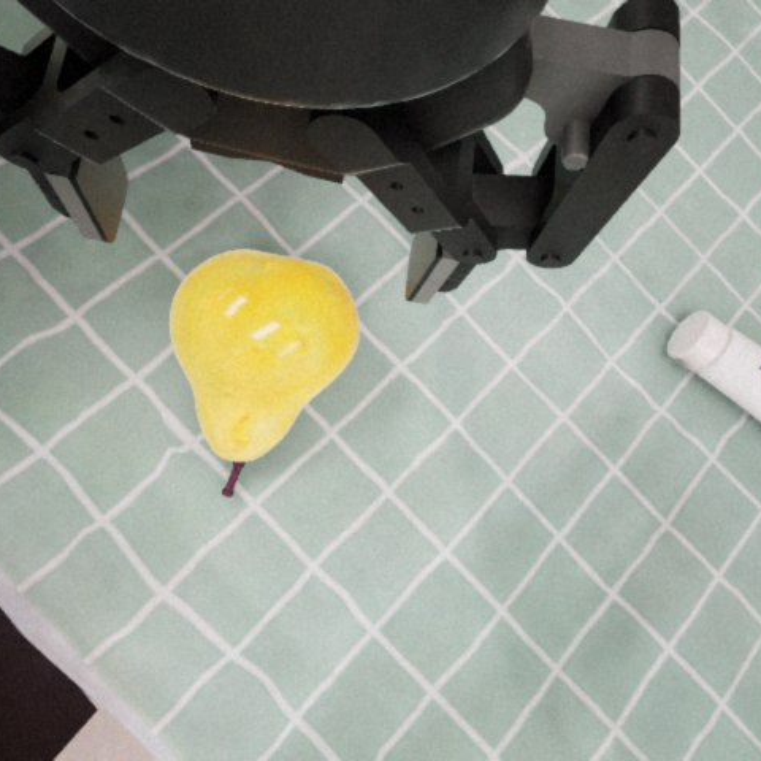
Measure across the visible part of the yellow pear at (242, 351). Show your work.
True size ≈ 6.7 cm
Edges: (176, 292), (304, 405)
Apparent size = √((304 - 176)² + (405 - 292)²) = 171 px
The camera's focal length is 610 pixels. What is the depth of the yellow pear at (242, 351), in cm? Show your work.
Distance = focal length · true size / apparent size = 610 · 6.7 / 171 = 23.9 cm
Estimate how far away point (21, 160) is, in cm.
12.9
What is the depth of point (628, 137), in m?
0.104
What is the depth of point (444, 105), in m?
0.103
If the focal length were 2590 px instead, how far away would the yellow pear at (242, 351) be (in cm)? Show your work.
Distance = focal length · true size / apparent size = 2590 · 6.7 / 171 = 101.5 cm
